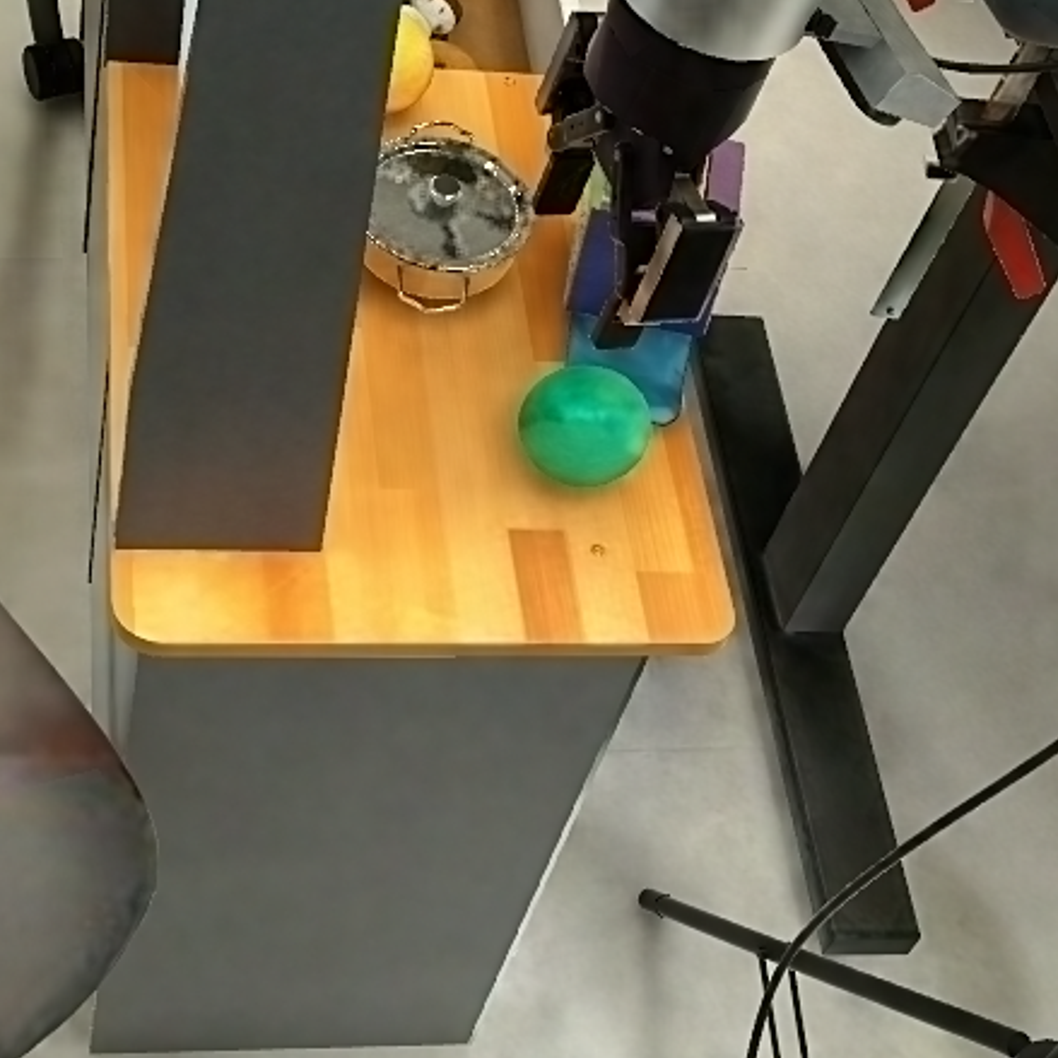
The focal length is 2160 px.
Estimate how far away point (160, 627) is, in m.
0.983
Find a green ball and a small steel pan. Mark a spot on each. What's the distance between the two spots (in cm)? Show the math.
Green ball: pixel (596, 420), depth ~ 102.7 cm
Small steel pan: pixel (461, 283), depth ~ 112.4 cm
Gap across the image ~ 9.6 cm
Depth gap = 112.4 - 102.7 = 9.7 cm
Total distance = sqrt(gap across the image**2 + depth gap**2) = sqrt(9.6**2 + 9.7**2) = 13.6 cm
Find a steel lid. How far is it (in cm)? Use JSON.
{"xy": [473, 230], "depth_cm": 112.9}
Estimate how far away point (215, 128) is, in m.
0.802
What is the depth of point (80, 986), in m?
0.987
